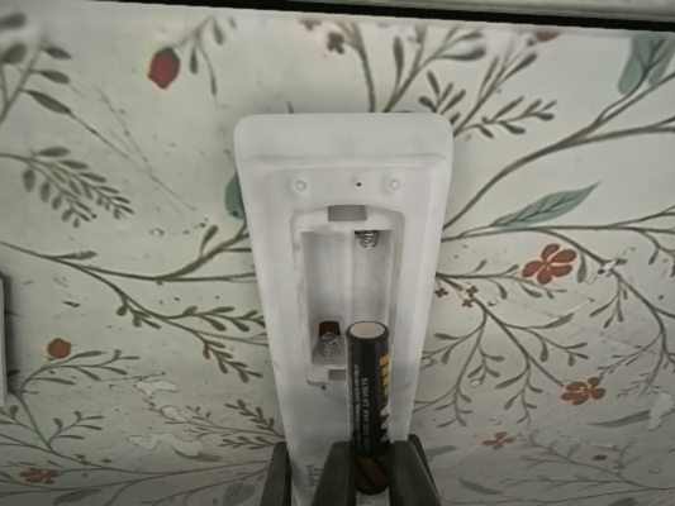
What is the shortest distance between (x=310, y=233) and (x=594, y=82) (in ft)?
0.26

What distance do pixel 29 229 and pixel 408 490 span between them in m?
0.12

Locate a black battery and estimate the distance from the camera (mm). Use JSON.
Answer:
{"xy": [369, 349], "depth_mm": 80}

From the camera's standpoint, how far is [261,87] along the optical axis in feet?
0.29

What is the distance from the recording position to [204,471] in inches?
7.10

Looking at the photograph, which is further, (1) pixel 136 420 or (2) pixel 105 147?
(1) pixel 136 420

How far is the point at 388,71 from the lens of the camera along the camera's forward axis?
8.6 cm

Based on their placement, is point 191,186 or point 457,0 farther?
point 191,186

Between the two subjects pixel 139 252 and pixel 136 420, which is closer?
pixel 139 252

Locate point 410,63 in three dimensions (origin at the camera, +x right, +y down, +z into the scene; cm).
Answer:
(1.7, -4.4, 8.5)

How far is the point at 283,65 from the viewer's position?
8.5 centimetres

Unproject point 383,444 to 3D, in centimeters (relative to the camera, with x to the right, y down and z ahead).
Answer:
(1.1, 4.6, 8.8)

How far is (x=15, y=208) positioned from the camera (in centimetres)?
10.3

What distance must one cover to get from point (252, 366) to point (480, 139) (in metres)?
0.11

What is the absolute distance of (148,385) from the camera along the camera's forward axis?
0.14 meters

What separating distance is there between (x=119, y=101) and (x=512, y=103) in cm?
9.3

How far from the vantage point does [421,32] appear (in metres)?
0.08

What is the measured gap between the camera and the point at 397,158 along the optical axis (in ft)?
0.24
